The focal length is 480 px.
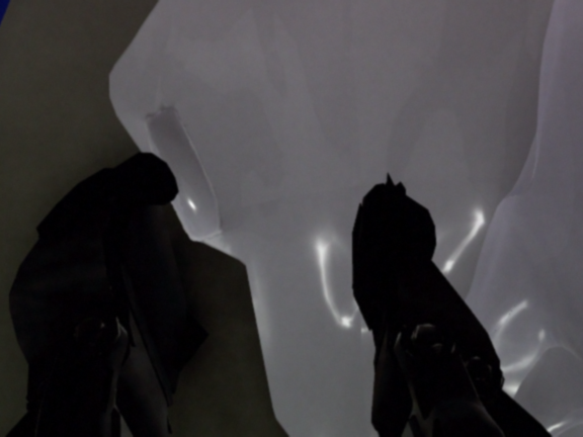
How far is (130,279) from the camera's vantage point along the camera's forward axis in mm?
90

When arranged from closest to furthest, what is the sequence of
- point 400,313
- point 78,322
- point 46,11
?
1. point 78,322
2. point 400,313
3. point 46,11

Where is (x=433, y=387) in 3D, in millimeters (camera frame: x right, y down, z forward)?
(22, 26, 76)

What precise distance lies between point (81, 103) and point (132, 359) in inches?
3.04

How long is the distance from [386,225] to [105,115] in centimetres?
7.9

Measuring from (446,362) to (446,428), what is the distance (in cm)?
1.3

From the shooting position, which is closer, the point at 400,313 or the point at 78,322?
the point at 78,322

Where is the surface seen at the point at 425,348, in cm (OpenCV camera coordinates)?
(2.2, 2.1, 8.1)

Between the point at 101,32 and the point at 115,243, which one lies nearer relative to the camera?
the point at 115,243

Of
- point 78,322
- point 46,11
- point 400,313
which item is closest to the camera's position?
point 78,322

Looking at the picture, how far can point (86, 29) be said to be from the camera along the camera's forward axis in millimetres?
123

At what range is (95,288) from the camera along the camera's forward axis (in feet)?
0.264

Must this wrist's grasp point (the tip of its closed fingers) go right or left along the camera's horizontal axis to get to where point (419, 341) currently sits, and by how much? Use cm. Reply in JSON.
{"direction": "right", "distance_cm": 2.8}

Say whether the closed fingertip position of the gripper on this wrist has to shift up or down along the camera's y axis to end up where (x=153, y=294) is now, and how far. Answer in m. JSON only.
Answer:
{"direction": "down", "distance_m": 0.019}

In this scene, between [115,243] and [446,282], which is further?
[446,282]

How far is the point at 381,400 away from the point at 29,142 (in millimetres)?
107

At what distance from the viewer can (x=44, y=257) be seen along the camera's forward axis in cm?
8.0

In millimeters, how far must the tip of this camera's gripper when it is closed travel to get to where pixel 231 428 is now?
70

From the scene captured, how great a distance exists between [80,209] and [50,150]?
5.0cm

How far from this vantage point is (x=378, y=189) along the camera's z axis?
0.401ft

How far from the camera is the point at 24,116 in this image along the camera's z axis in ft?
0.404

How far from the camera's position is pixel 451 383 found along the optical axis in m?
0.075

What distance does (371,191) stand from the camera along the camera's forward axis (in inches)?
4.84

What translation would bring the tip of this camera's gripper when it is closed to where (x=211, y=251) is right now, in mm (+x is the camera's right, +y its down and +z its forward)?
(-17, 12, 8)

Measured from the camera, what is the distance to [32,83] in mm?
122

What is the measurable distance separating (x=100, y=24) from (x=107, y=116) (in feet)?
0.078

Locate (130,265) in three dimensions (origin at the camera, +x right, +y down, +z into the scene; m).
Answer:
(-0.030, 0.009, 0.087)
